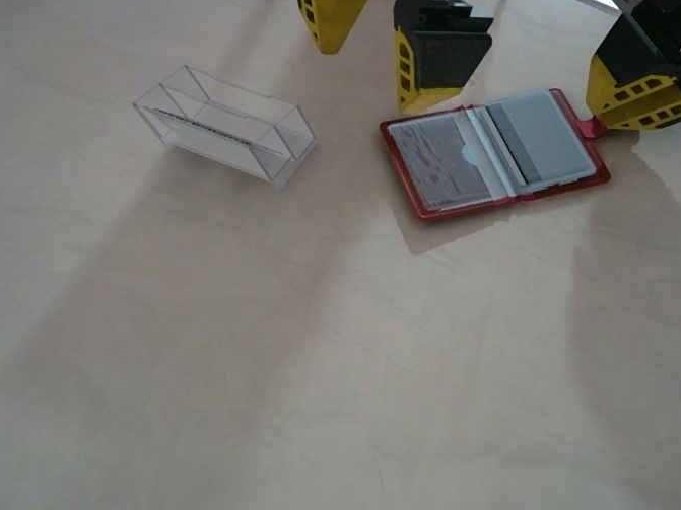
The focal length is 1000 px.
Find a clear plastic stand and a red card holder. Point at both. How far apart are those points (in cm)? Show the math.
Clear plastic stand: at (284, 135), depth ≈ 71.2 cm
Red card holder: at (541, 140), depth ≈ 74.1 cm
Gap in the image plane ≈ 18.9 cm
Depth gap = 74.1 − 71.2 = 2.9 cm
Total distance = √(gap in the image plane² + depth gap²) = √(18.9² + 2.9²) = 19.1 cm
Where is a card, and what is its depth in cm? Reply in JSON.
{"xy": [496, 134], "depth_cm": 74.9}
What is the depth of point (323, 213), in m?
0.72
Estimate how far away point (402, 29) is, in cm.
58.5
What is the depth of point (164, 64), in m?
0.84
